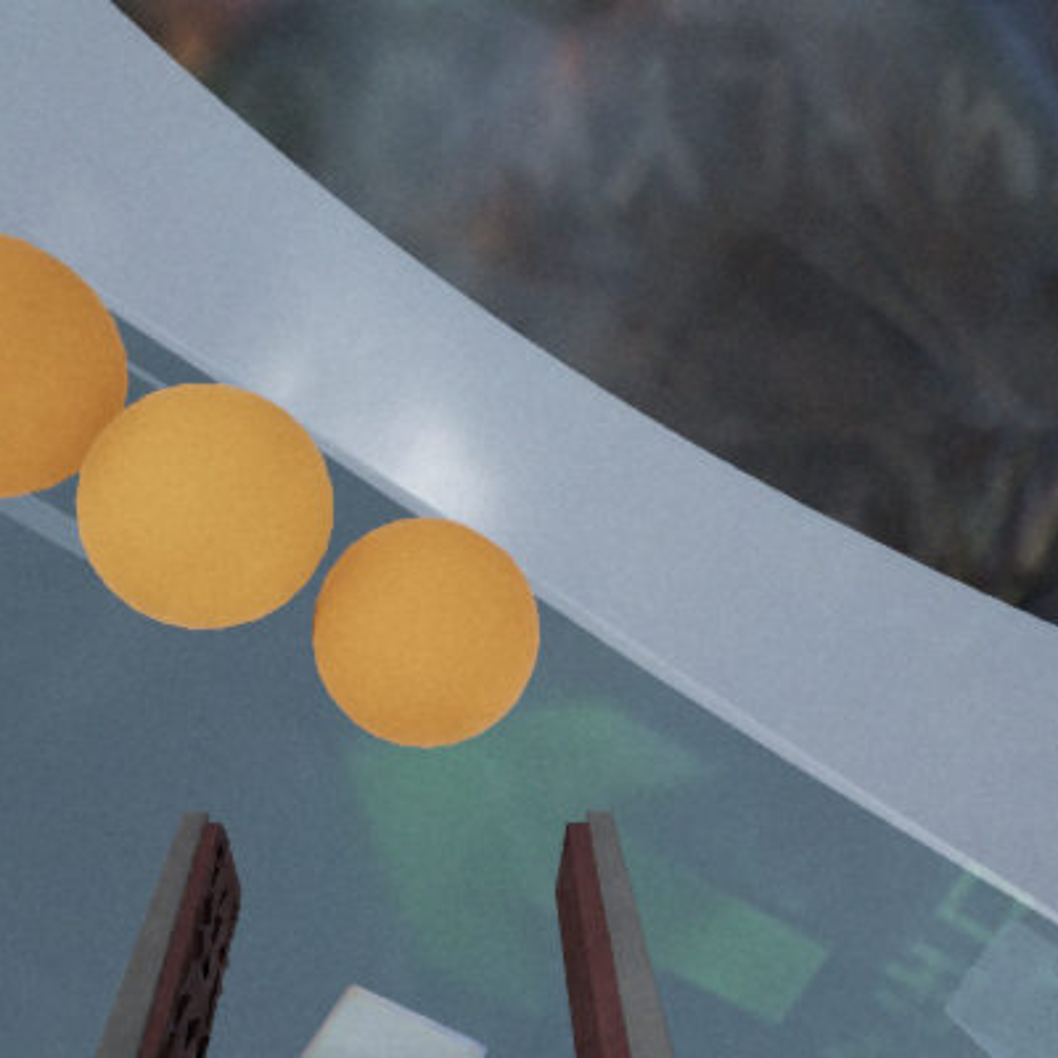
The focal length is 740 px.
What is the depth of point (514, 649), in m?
0.12
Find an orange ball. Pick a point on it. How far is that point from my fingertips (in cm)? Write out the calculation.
Where the fingertips would meet: at (399, 857), depth ~ 11.0 cm
Orange ball: at (466, 622), depth ~ 11.4 cm
Forward = object depth - fingertip depth = 11.4 - 11.0 = 0.4 cm
Right of the fingertips ~ 1.0 cm
Down from the fingertips ~ -3.4 cm
Distance = sqrt(forward**2 + right**2 + down**2) = sqrt(0.4**2 + 1.0**2 + (-3.4)**2) = 3.6 cm
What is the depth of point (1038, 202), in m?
0.18
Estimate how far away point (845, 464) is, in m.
0.18
